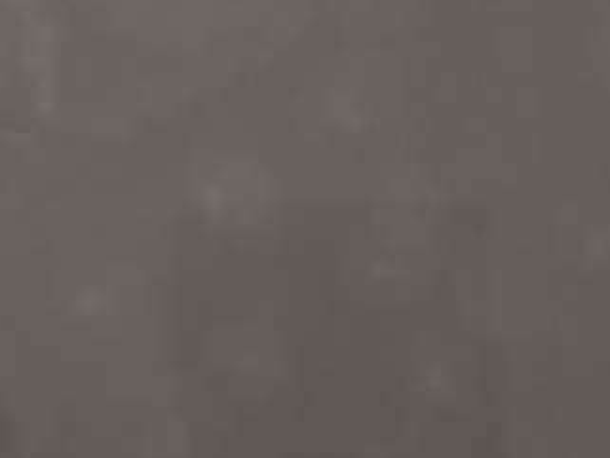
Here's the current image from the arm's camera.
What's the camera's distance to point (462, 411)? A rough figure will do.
15 cm
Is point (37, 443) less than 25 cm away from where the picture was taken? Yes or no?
yes
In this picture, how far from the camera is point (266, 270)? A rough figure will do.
15 cm
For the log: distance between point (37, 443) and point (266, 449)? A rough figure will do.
3 cm
